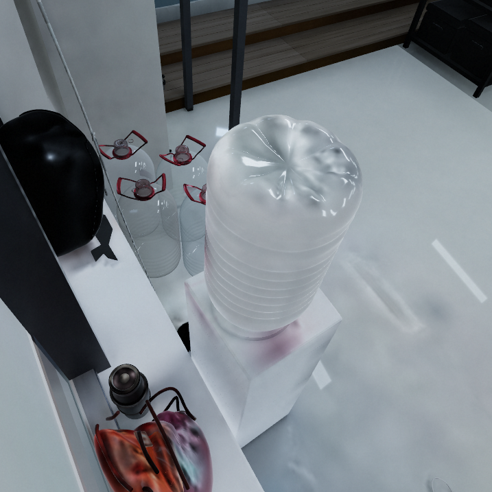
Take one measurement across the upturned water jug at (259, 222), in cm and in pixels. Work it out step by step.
Physical span ~ 23.2 cm
Opposite edges: (205, 220), (349, 226)
Span in pixels = sqrt((349 - 205)**2 + (226 - 220)**2) = 144 px
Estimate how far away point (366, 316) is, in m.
2.00
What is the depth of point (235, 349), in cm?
95.2
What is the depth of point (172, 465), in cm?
94.3
